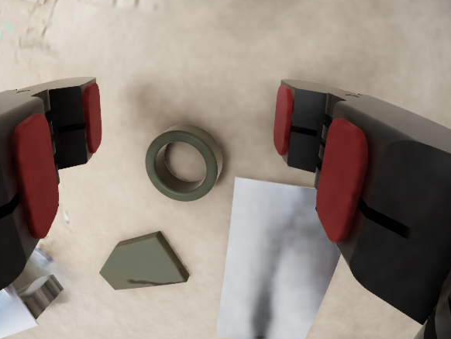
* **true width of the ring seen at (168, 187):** 5.6 centimeters.
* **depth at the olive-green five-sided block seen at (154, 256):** 26.0 centimeters.
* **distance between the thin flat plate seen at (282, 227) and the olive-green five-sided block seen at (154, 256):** 11.6 centimeters.
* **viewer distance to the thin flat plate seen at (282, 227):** 22.1 centimeters.
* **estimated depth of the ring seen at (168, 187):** 21.9 centimeters.
